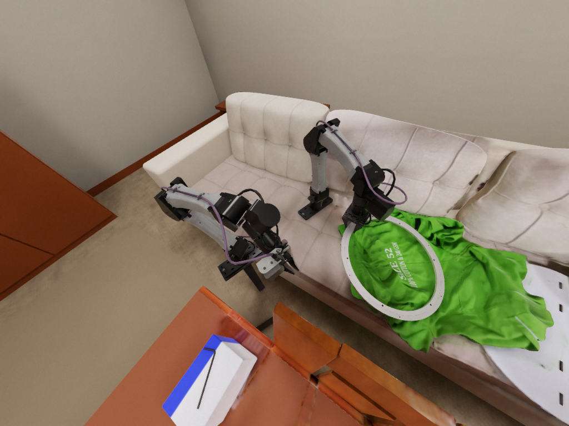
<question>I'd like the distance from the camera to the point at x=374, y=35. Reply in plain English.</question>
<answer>The distance from the camera to the point at x=374, y=35 is 53.2 in.</answer>
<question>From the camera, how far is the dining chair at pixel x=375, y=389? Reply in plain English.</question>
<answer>The distance between the camera and the dining chair at pixel x=375, y=389 comes out to 9.2 in.</answer>
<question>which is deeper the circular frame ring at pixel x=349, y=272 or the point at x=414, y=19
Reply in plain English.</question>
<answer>From the camera's viewpoint, the farther of the circular frame ring at pixel x=349, y=272 and the point at x=414, y=19 is the point at x=414, y=19.</answer>
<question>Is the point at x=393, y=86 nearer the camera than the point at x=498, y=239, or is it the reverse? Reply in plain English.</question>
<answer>In this photo, of the point at x=393, y=86 and the point at x=498, y=239, the one closer to the camera is the point at x=498, y=239.</answer>
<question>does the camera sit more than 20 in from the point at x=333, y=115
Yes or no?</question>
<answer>yes</answer>
